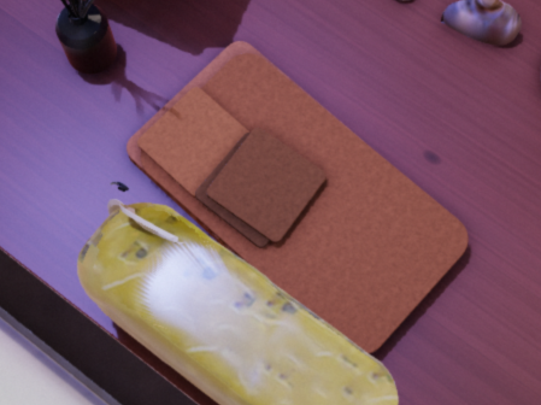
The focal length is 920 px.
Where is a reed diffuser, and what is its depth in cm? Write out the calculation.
Location: (95, 37)
Edges: (60, 42), (108, 24)
Span in pixels = sqrt((108 - 60)**2 + (42 - 24)**2) = 51 px
True span ~ 6.2 cm
Depth = focal length * true span / span in pixels = 920 * 6.2 / 51 = 111.8 cm
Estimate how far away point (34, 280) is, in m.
1.869
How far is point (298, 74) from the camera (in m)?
1.167
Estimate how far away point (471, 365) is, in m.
1.056
